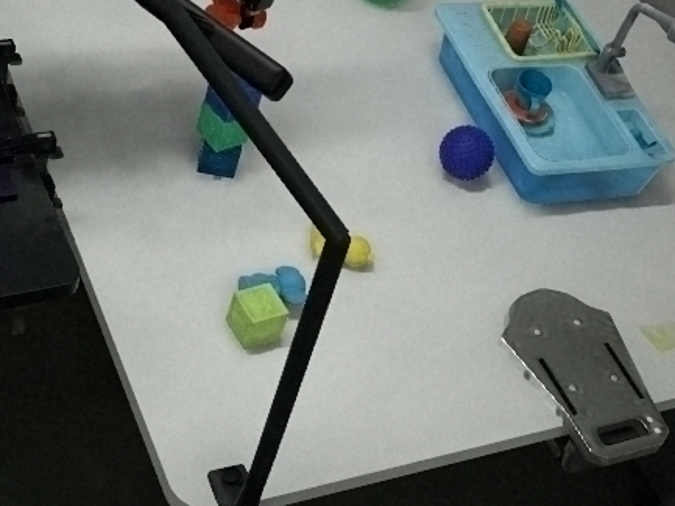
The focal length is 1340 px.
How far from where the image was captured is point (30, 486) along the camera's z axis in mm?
2352

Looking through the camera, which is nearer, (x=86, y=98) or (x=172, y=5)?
(x=172, y=5)

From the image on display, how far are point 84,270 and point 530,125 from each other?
2.488 ft

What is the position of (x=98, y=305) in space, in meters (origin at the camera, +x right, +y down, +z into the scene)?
(-0.304, 0.068, 1.710)

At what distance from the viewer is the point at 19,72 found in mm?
1963

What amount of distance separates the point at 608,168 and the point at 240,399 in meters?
0.710

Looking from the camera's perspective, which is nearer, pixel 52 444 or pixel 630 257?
pixel 630 257

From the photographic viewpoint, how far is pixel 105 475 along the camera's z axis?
7.891 ft

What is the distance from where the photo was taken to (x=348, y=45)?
221.0 centimetres

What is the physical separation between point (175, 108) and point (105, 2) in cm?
25.9

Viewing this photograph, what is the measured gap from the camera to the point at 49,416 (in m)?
2.459

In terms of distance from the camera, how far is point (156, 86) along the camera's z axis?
2019mm

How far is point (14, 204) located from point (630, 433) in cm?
85.3

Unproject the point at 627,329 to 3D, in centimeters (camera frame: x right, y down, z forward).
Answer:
(41.5, 10.9, 192.2)

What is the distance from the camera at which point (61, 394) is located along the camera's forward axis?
8.195 ft

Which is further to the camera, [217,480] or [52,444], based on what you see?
[52,444]

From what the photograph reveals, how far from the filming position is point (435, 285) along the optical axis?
188.3 cm
